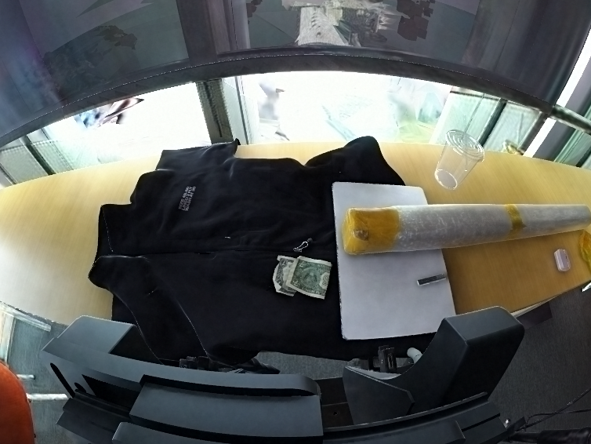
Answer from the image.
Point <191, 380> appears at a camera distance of 3.3 cm.
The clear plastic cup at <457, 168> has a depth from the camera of 46.7 cm.
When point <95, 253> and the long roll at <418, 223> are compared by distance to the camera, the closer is the long roll at <418, 223>.
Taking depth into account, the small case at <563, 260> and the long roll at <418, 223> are 47.9 cm apart.
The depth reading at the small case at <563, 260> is 39.2 cm.
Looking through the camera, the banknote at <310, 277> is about 40.4 cm away.
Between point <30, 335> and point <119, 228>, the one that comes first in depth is point <119, 228>.
